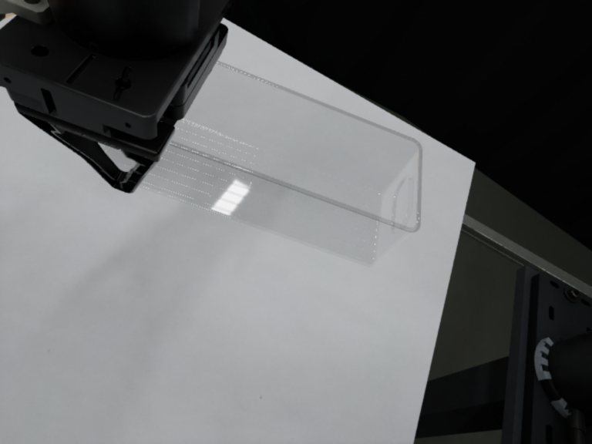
I want to know how far the spot at (x=177, y=113) is from the camera. Report lengths in metres.
0.17 m.
Answer this for the image: the spot at (x=48, y=95) closer to the camera than the clear plastic long tray at (x=308, y=186)? Answer yes or no.
Yes.
Guess how far the spot at (x=487, y=135) is from the lens. Report lengths in metres.
1.47 m.
Please determine whether the spot at (x=494, y=304) is closer to the camera than the spot at (x=411, y=82). Answer yes or no.
Yes.
